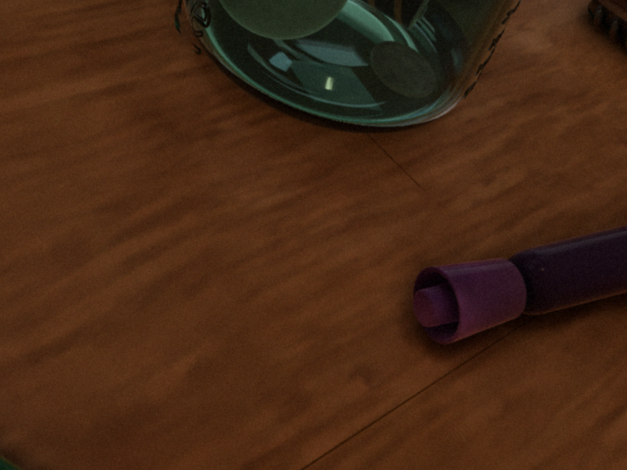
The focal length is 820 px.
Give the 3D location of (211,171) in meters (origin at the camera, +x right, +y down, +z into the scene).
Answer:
(-0.027, -0.017, 0.215)

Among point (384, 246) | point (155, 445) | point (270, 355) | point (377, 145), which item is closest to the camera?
point (155, 445)

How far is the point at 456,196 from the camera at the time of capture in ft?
0.77

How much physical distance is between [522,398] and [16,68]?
0.16 meters

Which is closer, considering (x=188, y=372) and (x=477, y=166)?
(x=188, y=372)

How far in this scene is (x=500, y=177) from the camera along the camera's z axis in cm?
24.7

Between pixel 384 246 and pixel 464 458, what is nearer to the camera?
pixel 464 458

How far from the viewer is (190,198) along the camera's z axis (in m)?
0.21

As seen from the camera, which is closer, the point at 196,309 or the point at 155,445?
the point at 155,445

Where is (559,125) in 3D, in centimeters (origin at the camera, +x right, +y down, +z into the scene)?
(8.2, -3.7, 27.4)

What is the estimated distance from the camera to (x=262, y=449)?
167mm

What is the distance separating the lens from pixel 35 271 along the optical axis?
180 mm

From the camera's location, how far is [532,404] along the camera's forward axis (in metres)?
0.19

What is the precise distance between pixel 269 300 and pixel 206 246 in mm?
21

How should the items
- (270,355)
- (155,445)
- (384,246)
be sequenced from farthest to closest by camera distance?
(384,246) → (270,355) → (155,445)

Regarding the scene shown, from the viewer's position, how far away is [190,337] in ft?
0.59

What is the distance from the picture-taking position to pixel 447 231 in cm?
22.5

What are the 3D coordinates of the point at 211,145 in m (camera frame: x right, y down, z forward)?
(-0.028, -0.024, 0.222)

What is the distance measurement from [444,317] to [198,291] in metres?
0.06

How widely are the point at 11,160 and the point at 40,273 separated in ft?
0.12

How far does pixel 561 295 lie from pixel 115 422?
10.9 cm

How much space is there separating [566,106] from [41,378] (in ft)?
0.65

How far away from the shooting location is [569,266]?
202 mm
